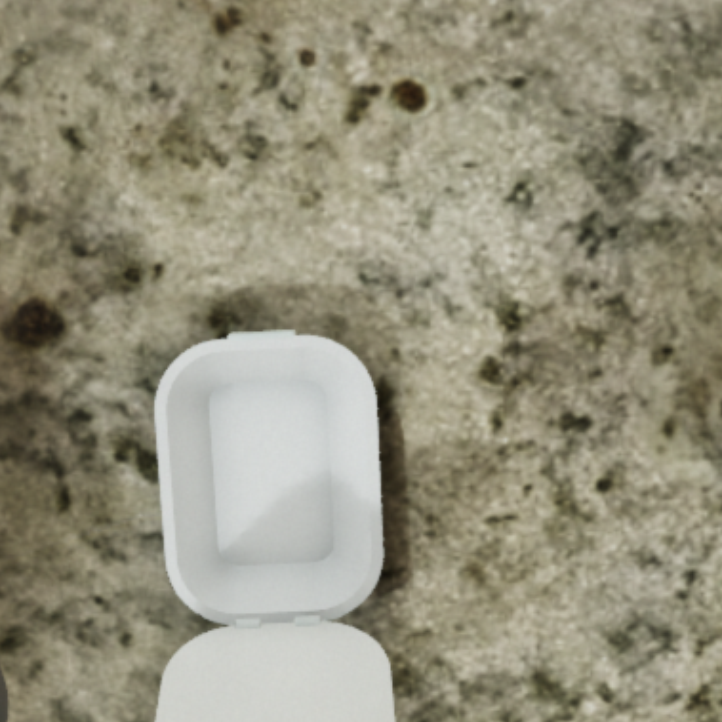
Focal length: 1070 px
Estimate the distance from the camera to the white pill box @ (282, 715). [cm] Round it.

20

Quick one: depth of the spot at (92, 684) (cm)? Round it.

24

please estimate depth for the spot at (12, 159)
[cm] Round it.

22

What distance is the spot at (357, 711) from the camera at (cm)? Round it.

20

What's the distance to the spot at (200, 530) from the camera position (cm)? Round it.

23

